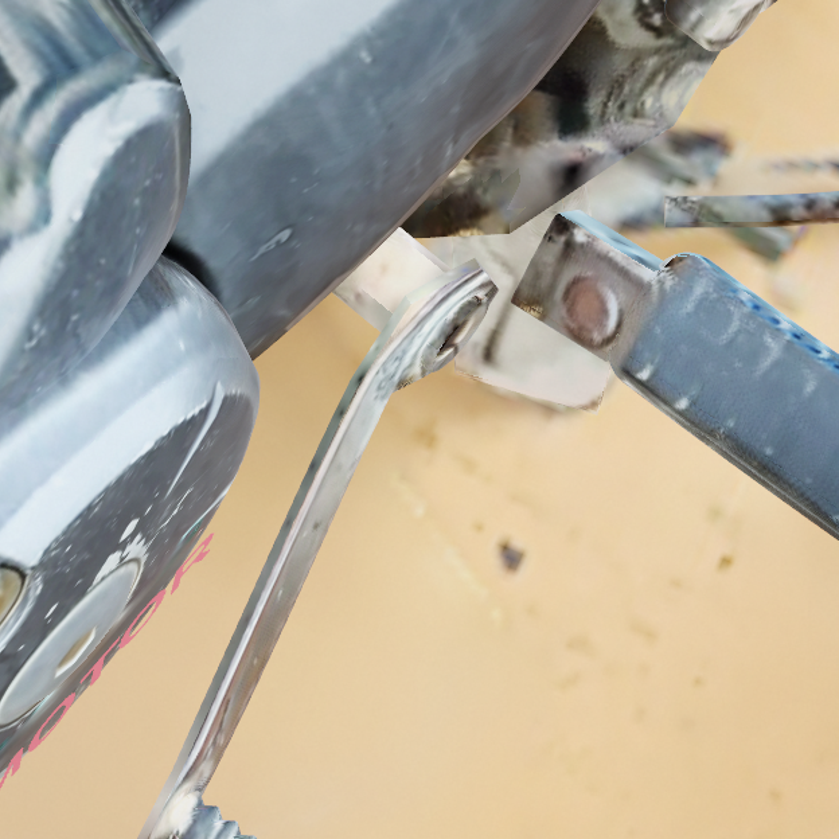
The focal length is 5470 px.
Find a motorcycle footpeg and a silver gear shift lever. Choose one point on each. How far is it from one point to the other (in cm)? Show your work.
Motorcycle footpeg: pixel (690, 320), depth: about 115.9 cm
Silver gear shift lever: pixel (186, 834), depth: about 113.4 cm
Difference across the image: about 15.2 cm
Depth difference = 115.9 - 113.4 = 2.5 cm
Total distance = sqrt(difference across the image^2 + depth difference^2) = sqrt(15.2^2 + 2.5^2) = 15.4 cm
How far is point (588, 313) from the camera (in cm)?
116.5
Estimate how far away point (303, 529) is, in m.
1.14
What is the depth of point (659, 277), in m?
1.17
